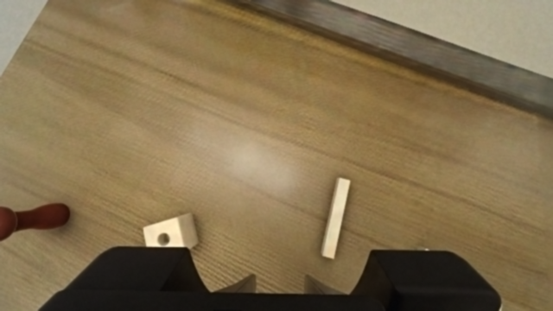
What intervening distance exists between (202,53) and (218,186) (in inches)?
5.51

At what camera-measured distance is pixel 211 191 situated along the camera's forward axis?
20.4cm

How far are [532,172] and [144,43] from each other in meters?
0.401

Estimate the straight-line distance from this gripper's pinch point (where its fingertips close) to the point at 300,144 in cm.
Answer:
11.6

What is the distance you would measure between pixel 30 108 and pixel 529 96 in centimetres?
50.3

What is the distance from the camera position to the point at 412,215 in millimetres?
193

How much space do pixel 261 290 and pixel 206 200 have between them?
96mm

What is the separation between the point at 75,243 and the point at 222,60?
22.9 cm

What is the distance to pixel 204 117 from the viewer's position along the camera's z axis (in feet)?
0.704

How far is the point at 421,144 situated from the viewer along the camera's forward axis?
202 mm

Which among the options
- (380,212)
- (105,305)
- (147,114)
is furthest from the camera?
(147,114)

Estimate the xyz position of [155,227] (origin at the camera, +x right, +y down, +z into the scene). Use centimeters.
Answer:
(-9.9, 5.9, 17.4)

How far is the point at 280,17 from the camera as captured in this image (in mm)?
236

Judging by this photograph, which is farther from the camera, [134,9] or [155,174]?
[134,9]

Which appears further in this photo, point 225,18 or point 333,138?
point 225,18

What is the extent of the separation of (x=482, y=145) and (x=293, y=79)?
19.0cm

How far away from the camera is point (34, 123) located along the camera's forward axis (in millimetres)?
222

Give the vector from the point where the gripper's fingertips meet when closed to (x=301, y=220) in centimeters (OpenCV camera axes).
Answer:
(2.0, -2.4, 5.3)

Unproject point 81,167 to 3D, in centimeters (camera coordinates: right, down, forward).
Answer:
(-19.6, 1.2, 21.3)

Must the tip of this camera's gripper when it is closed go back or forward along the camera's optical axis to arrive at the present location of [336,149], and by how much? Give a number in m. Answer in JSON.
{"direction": "forward", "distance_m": 0.060}

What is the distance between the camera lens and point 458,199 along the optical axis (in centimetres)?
19.3

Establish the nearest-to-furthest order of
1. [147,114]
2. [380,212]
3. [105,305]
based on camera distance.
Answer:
[105,305] → [380,212] → [147,114]

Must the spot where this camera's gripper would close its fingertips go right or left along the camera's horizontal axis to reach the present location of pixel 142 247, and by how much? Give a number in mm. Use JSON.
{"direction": "left", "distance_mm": 33}

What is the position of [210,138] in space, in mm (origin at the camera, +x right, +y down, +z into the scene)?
(-66, -17, 212)

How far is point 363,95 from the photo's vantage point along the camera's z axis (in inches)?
8.29

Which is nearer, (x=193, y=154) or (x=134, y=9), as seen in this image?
(x=193, y=154)

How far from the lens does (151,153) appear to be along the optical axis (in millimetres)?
212
